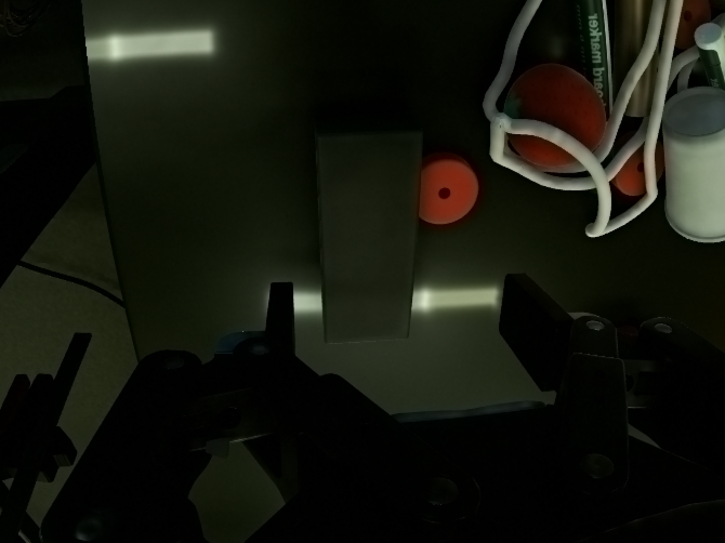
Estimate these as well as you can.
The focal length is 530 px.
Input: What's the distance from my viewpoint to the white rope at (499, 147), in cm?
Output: 21.8
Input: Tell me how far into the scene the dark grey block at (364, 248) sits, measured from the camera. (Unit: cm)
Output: 25.1
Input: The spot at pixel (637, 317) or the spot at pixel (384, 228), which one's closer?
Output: spot at pixel (384, 228)
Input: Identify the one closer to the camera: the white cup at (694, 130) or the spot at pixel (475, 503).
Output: spot at pixel (475, 503)
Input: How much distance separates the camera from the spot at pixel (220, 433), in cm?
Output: 11.1
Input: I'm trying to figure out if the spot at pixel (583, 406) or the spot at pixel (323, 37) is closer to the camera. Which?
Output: spot at pixel (583, 406)
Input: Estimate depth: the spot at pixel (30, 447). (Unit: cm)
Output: 35.8
